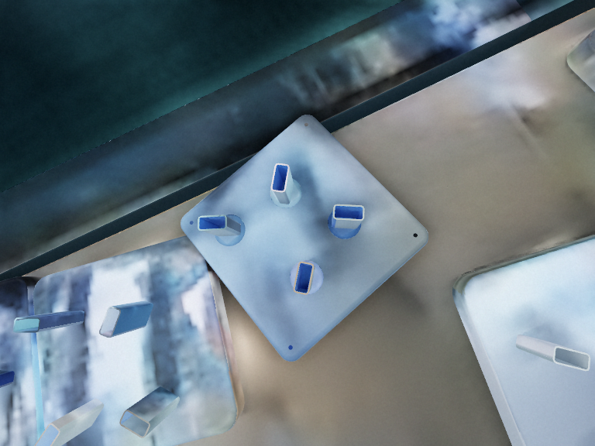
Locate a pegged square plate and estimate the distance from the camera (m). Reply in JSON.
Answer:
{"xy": [290, 207], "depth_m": 0.210}

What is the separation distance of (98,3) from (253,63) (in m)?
0.184

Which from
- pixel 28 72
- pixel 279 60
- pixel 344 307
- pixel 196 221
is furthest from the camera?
pixel 28 72

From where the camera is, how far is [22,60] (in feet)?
0.948

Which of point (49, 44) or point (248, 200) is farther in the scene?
point (49, 44)

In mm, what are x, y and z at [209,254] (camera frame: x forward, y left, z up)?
(210, 65, -23)

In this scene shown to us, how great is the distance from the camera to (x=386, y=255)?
19.8cm

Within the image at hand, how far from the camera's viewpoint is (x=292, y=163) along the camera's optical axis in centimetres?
21.6

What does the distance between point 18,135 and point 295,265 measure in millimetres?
298

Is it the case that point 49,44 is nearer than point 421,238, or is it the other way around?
point 421,238

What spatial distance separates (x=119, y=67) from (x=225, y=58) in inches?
4.12

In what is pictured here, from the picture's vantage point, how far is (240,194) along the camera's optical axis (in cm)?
21.6

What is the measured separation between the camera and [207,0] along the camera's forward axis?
0.923 ft

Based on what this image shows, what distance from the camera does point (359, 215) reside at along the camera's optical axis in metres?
0.184

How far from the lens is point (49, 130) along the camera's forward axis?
0.271 metres

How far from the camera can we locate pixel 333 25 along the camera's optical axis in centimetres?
26.3

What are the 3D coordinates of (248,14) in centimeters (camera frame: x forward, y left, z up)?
(27.4, 4.7, 20.0)

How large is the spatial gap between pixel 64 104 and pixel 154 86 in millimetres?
91
